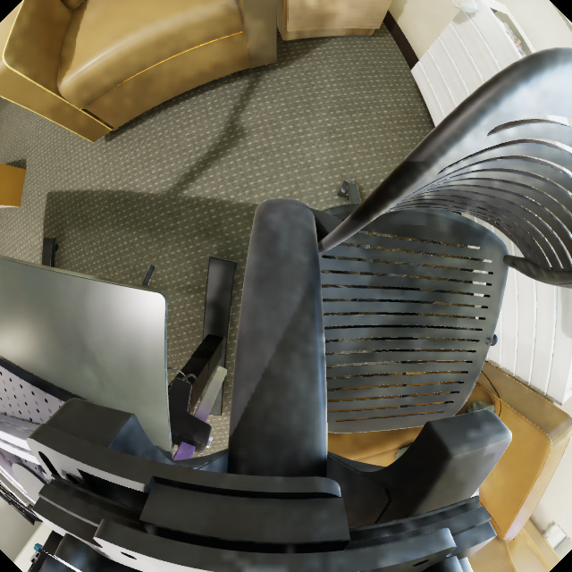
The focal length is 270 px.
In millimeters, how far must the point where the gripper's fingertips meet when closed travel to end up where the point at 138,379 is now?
147

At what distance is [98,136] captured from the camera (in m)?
0.74

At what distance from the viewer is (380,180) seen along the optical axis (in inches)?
34.59

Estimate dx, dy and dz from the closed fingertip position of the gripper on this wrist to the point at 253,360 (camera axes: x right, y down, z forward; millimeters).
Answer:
(-12, -59, 5)

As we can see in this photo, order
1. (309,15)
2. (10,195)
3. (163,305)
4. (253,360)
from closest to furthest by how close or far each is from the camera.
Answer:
(253,360), (163,305), (309,15), (10,195)

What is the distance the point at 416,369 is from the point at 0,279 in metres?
0.72

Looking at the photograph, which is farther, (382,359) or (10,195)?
(10,195)

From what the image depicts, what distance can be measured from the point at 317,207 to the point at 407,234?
0.48 metres

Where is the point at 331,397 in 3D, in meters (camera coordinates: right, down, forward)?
(0.089, 0.219, 0.491)

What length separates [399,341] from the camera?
1.660 feet

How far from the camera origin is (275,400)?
5.02 inches

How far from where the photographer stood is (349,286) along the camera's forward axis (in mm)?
552

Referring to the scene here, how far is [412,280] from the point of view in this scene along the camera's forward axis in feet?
1.63

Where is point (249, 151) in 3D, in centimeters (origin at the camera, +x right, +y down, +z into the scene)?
(-12.8, -47.5, 85.9)

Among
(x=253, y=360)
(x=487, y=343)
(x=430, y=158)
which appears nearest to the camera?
(x=430, y=158)

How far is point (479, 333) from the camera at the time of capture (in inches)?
18.99

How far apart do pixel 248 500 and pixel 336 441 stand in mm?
732

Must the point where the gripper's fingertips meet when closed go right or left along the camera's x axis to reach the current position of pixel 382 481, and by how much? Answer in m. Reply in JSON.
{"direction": "right", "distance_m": 0.033}

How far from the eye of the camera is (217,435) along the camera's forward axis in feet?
3.38

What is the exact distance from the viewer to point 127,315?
0.20 meters

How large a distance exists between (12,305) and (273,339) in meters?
0.31

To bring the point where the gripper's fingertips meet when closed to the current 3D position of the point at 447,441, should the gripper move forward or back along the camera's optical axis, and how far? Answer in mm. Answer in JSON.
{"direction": "back", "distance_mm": 96}

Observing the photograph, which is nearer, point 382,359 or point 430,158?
point 430,158

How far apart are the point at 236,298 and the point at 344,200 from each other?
1.691ft

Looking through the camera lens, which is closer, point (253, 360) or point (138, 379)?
point (253, 360)

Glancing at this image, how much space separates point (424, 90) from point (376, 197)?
3.074ft

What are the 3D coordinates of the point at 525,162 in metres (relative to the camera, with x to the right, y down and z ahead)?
(0.201, -0.104, 0.143)
